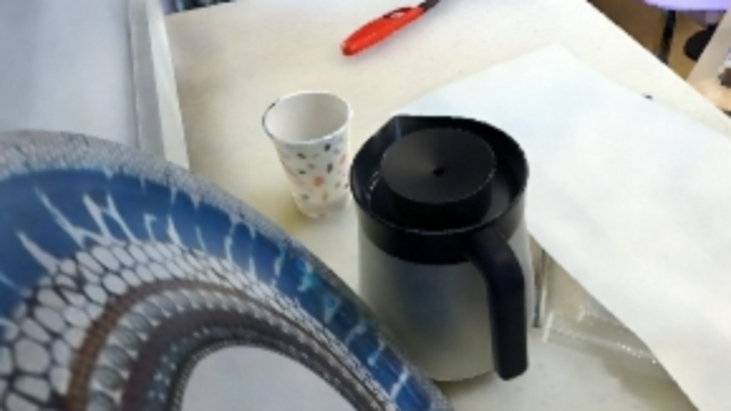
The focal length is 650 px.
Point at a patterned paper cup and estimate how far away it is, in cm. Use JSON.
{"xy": [293, 127], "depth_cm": 68.6}
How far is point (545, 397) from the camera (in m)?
0.536
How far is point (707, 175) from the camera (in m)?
0.689
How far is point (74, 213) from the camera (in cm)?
29.1
